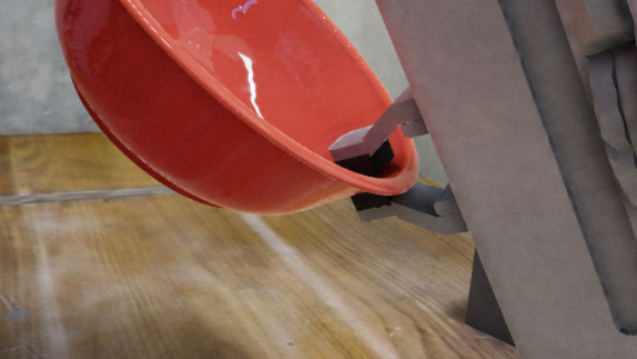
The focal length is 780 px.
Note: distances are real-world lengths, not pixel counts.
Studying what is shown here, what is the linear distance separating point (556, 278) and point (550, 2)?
94mm

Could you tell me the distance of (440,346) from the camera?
1.525ft

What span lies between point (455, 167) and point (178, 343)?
9.58 inches

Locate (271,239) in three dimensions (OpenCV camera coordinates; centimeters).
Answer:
(-3.7, 4.7, 61.1)

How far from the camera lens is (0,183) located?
695 millimetres

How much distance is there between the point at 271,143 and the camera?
8.94 inches

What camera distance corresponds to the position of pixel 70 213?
635 millimetres

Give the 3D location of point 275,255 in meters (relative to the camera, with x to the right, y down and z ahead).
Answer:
(-0.032, 0.056, 0.582)

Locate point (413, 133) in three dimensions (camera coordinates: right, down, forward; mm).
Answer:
(33, -16, 274)

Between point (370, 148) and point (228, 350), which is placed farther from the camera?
point (228, 350)

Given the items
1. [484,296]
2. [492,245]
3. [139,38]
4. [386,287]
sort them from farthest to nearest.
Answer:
[386,287] > [484,296] > [492,245] > [139,38]

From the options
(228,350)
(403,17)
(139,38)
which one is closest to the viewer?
(139,38)

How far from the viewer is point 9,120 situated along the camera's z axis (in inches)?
33.75

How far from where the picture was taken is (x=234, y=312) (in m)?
0.488

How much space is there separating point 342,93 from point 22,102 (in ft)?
2.010

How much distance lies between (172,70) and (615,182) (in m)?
0.140

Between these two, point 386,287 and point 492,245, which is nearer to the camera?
point 492,245

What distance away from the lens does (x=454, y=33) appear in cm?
24.2

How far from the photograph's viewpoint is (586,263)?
0.258 meters

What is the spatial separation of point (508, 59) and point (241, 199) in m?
0.096

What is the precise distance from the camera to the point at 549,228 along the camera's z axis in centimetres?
25.8

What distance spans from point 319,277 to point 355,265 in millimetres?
37

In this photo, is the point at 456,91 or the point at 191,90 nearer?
the point at 191,90
